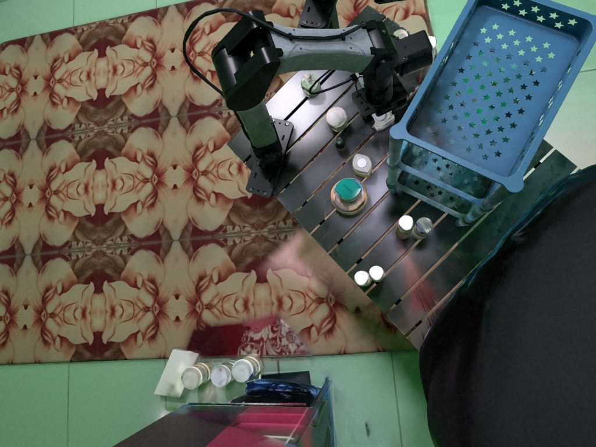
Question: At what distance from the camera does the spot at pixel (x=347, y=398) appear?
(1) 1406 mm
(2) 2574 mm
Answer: 1

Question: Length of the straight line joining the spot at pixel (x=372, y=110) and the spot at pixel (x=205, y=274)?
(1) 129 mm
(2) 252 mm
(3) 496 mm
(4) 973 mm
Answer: 4

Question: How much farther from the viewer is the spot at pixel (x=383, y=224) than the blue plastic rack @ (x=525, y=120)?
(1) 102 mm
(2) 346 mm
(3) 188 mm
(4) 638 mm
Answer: 2

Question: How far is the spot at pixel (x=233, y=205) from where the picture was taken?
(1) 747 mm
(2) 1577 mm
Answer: 2

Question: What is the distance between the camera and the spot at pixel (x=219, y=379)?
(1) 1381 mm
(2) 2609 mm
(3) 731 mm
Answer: 1

